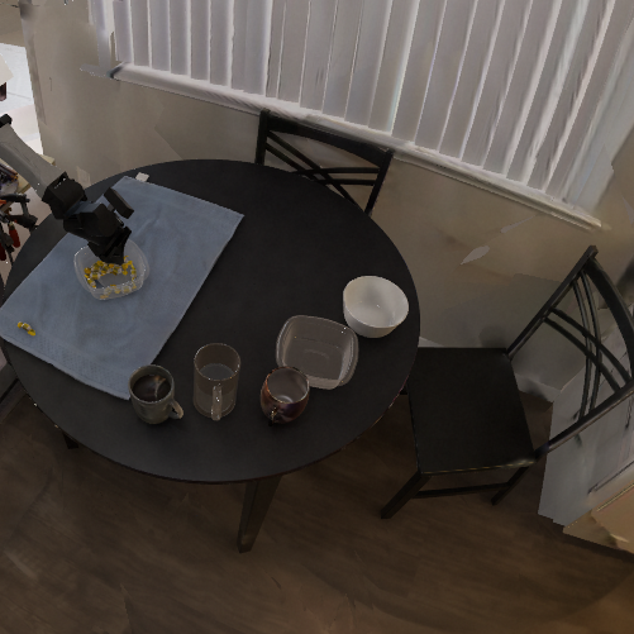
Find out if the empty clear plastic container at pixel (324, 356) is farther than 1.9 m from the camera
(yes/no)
no
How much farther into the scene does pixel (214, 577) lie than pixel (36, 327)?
Close to 0.43 m.
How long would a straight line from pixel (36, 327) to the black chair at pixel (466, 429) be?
About 1.22 m, straight-line.
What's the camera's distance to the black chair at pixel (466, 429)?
Its depth is about 1.59 m.
